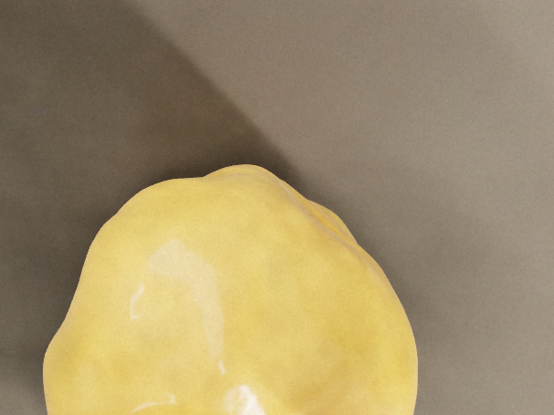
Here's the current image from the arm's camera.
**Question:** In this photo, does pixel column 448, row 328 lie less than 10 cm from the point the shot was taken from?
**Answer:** No.

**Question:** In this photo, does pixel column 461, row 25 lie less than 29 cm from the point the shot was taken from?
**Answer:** Yes.

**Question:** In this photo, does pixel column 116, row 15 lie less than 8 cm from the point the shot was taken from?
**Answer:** No.

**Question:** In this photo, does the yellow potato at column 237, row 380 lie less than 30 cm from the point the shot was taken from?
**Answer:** Yes.

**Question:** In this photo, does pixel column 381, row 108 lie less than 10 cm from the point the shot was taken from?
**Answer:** No.

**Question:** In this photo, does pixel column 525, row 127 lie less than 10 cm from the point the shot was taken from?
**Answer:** No.

